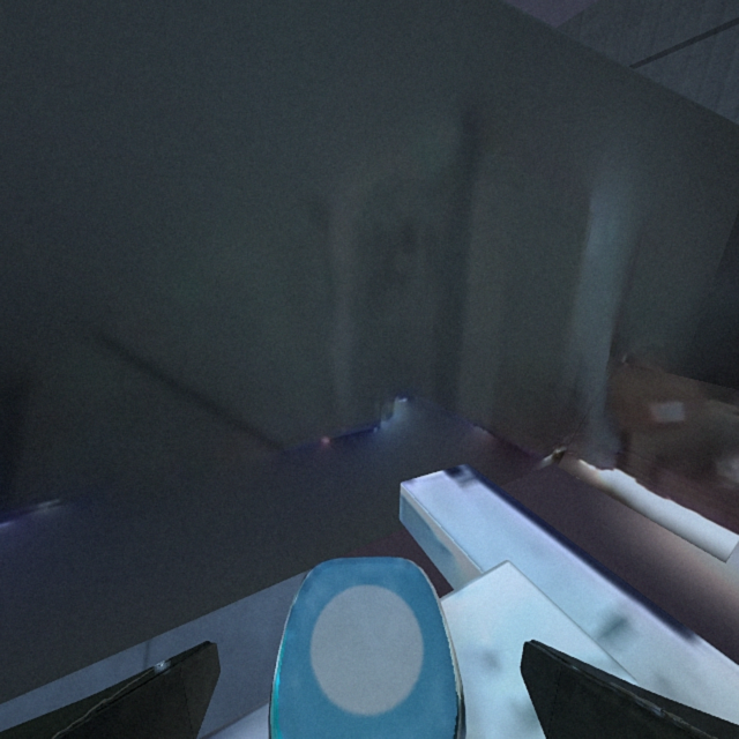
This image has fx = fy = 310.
The point at (412, 621) sits five inches from the camera.
The estimated depth of the point at (188, 695) from the camera is three inches.
The distance from the camera to the point at (304, 584) exceeds that to the point at (413, 659) by one inch.
